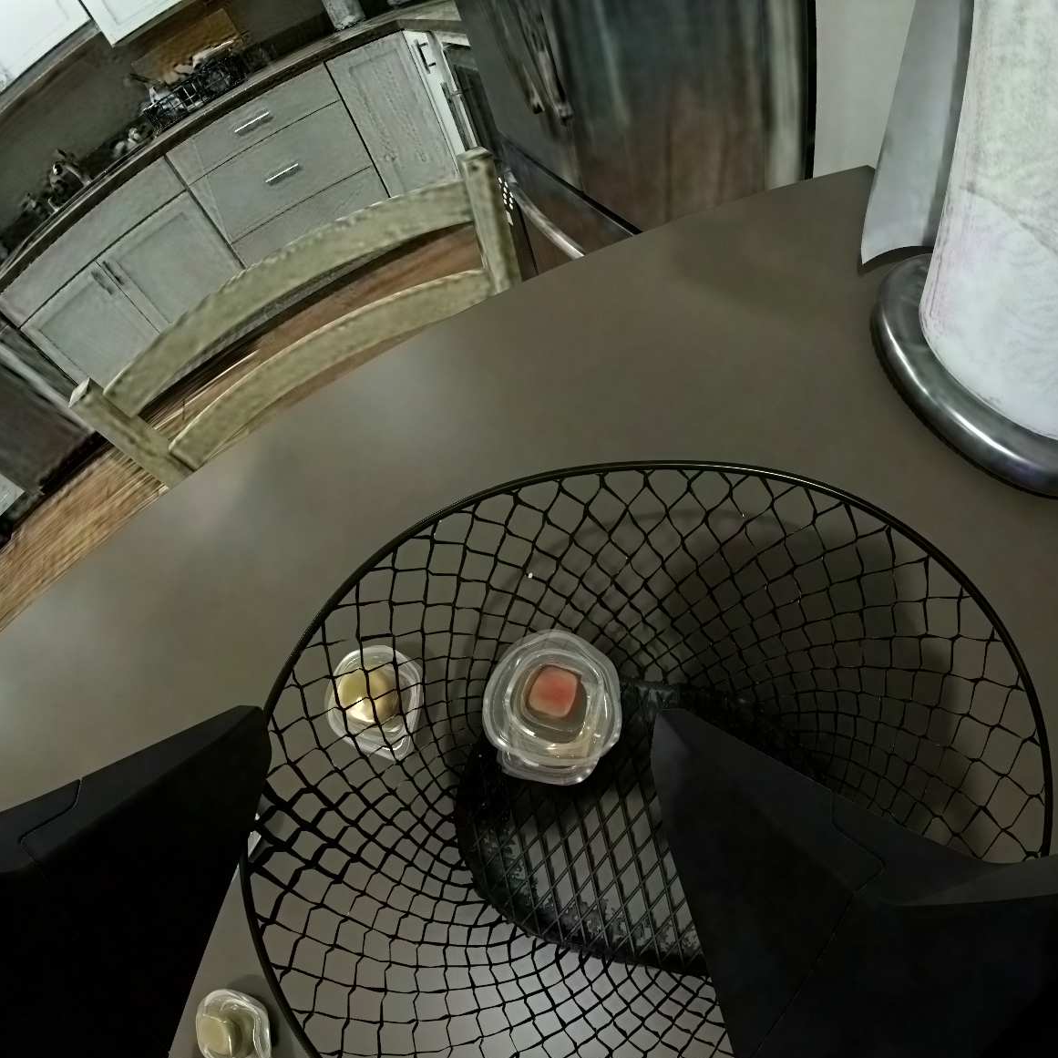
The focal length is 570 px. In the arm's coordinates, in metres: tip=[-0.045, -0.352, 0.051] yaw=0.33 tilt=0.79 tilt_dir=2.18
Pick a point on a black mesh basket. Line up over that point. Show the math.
Black mesh basket: at (497, 882)
Going straight down, the gripper lands at: (574, 794)
Offset right in the image ≈ -0.031 m
Offset up in the image ≈ -0.035 m
Image right, in the arm's axes = (cos(yaw), sin(yaw)) = (cos(0.33), sin(0.33)) = (0.946, 0.324)
Image up, in the arm's axes = (-sin(yaw), cos(yaw)) = (-0.324, 0.946)
Move = offset right × image right + offset up × image up = -0.031 × (0.946, 0.324) + (-0.035) × (-0.324, 0.946) = (-0.018, -0.043) m
Goal = tip + move = (-0.045, -0.352) + (-0.018, -0.043) = (-0.063, -0.395) m
Distance to move = √((-0.018)² + (-0.043)²) = 0.047 m
Lined up before moving (within 0.02 m)? 0.047 ≥ 0.02, so no
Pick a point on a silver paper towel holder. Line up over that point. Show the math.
Silver paper towel holder: at (1008, 439)
Going straight down, the gripper lands at: (574, 794)
Offset right in the image ≈ 0.229 m
Offset up in the image ≈ 0.128 m
Image right, in the arm's axes = (cos(yaw), sin(yaw)) = (cos(0.33), sin(0.33)) = (0.946, 0.324)
Image up, in the arm's axes = (-sin(yaw), cos(yaw)) = (-0.324, 0.946)
Move = offset right × image right + offset up × image up = 0.229 × (0.946, 0.324) + 0.128 × (-0.324, 0.946) = (0.175, 0.195) m
Goal = tip + move = (-0.045, -0.352) + (0.175, 0.195) = (0.130, -0.157) m
Distance to move = √(0.175² + 0.195²) = 0.262 m
Lined up before moving (within 0.02 m)? 0.262 ≥ 0.02, so no
